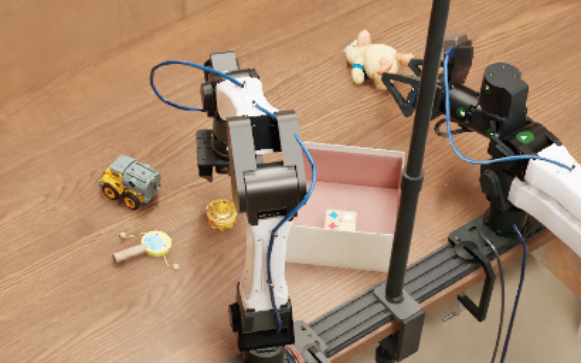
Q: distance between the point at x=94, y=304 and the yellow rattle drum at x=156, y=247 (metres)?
About 0.15 meters.
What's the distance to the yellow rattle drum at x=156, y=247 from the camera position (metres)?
About 2.19 meters.
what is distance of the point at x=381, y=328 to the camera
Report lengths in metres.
About 2.11 meters.
